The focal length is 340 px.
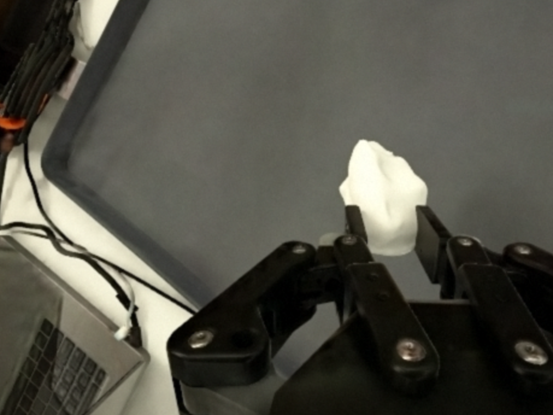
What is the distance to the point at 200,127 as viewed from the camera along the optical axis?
1.190ft

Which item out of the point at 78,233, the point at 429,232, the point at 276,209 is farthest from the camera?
the point at 78,233

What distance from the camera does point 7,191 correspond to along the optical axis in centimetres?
48.1

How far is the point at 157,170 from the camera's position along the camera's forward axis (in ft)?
1.264

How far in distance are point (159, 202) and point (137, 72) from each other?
0.469 ft

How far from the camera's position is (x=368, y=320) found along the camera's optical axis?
0.261 ft

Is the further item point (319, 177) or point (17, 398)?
point (17, 398)

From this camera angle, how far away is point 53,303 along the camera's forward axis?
435 millimetres

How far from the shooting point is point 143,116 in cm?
39.2

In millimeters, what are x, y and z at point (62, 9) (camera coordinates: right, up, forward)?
(-234, 223, 418)

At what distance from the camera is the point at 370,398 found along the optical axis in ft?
0.218

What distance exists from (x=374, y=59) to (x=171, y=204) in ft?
0.816

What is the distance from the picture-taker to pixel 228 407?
79 millimetres

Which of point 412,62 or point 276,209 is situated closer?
point 412,62

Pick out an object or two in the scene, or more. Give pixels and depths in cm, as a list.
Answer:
- grey laptop [13, 334]: 46.1 cm

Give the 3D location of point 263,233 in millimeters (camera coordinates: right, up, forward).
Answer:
(-9, -25, 336)

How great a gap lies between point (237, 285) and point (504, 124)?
259mm
